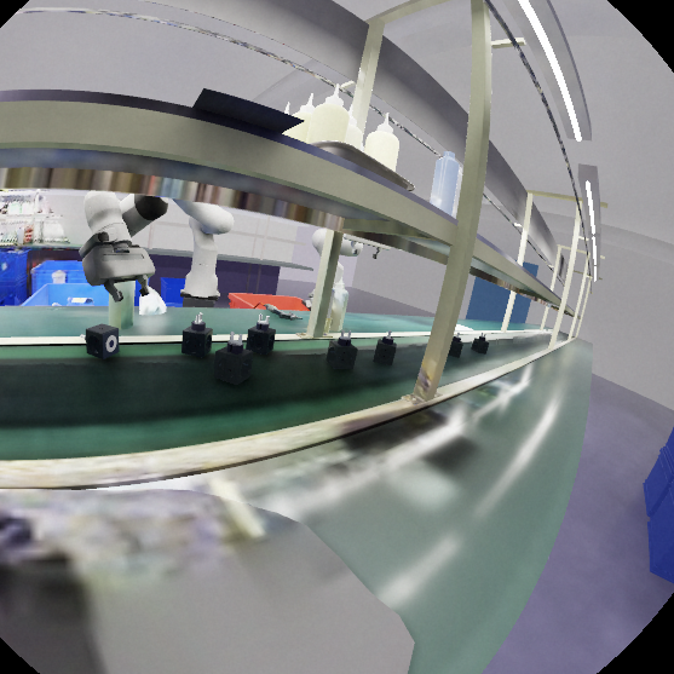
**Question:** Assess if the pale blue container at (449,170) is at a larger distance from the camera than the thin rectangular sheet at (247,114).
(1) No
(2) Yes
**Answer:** (2)

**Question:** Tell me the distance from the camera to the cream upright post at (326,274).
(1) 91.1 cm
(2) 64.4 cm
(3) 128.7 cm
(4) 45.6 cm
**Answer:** (1)

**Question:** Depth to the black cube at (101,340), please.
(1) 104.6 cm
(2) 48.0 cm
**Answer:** (2)

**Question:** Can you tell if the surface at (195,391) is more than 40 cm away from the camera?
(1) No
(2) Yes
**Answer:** (2)

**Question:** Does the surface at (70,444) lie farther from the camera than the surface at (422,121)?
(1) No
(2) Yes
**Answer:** (1)

